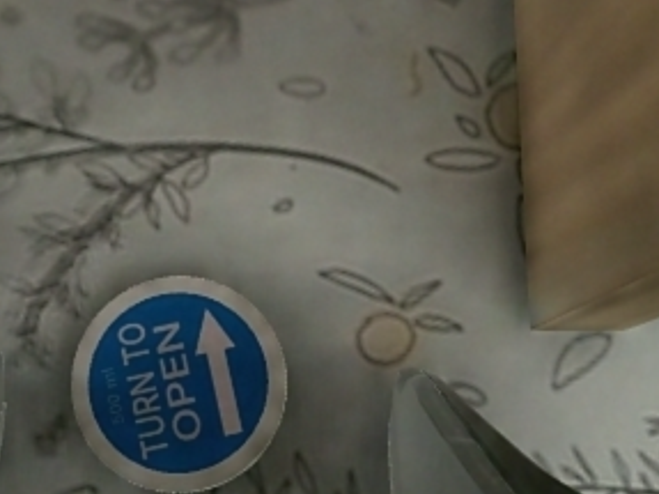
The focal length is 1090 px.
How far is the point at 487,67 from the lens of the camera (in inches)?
6.93

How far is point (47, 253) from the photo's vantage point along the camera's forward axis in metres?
0.17

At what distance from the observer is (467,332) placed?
0.549 feet

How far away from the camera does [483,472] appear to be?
11.1 cm

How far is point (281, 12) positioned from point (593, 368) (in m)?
0.07

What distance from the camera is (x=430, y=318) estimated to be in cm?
16.7

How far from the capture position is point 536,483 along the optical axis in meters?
0.11

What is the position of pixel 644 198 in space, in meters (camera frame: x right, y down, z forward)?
(0.034, -0.005, 0.120)

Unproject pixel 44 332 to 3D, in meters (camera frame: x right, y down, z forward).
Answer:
(-0.043, 0.013, 0.162)

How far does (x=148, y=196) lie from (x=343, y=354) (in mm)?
39

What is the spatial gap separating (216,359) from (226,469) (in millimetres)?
15

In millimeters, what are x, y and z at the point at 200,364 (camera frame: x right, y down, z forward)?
(-18, 16, 148)

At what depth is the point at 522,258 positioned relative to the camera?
0.559 feet

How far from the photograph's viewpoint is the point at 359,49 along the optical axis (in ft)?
0.57

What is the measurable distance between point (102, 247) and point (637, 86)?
83 mm

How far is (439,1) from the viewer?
0.18 metres
